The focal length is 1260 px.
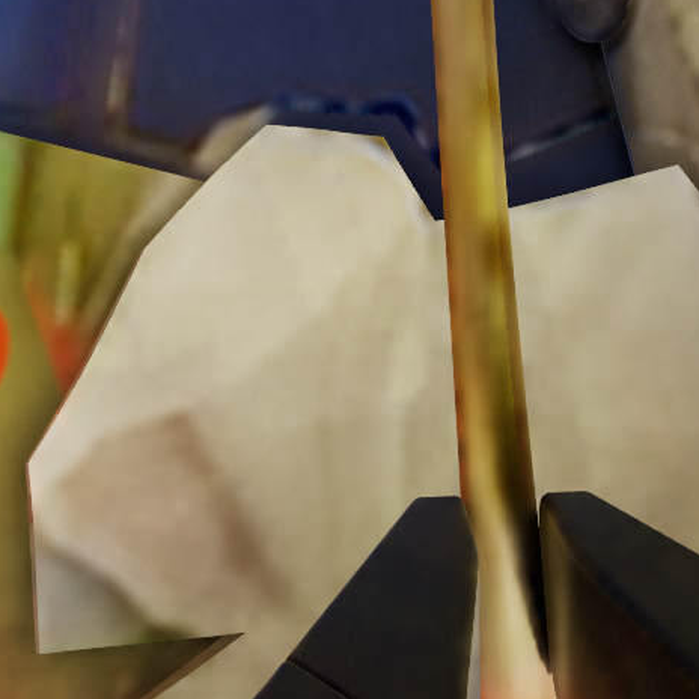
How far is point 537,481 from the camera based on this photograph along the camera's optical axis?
24.0cm

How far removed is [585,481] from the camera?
0.241m

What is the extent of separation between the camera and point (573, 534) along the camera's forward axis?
3.76 inches

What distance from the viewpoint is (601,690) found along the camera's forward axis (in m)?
0.089

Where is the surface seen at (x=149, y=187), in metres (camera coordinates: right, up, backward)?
(-0.037, 0.030, -0.234)

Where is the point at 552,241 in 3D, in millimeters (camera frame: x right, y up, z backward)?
(40, 21, -248)

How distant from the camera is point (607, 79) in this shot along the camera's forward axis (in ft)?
0.958

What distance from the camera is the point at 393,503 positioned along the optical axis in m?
0.234

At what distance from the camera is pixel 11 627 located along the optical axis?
216mm

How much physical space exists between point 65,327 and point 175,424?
0.087ft

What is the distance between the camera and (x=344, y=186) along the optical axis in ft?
0.790

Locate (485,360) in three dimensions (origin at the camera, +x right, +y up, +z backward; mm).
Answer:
(12, -1, -110)

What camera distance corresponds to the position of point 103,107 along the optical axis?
239 millimetres

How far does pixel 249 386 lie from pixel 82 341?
3.1 centimetres
